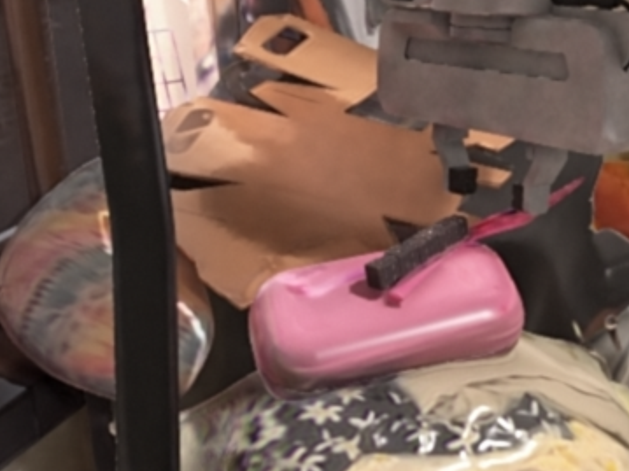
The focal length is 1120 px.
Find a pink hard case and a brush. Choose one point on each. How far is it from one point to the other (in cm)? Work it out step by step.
Pink hard case: pixel (344, 342), depth ~ 62.1 cm
Brush: pixel (395, 261), depth ~ 64.5 cm
Gap in the image plane ~ 5.2 cm
Depth gap = 64.5 - 62.1 = 2.4 cm
Distance = sqrt(gap in the image plane**2 + depth gap**2) = sqrt(5.2**2 + 2.4**2) = 5.7 cm
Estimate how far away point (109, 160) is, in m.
0.346
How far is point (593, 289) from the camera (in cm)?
102.9
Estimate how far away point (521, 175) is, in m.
1.015
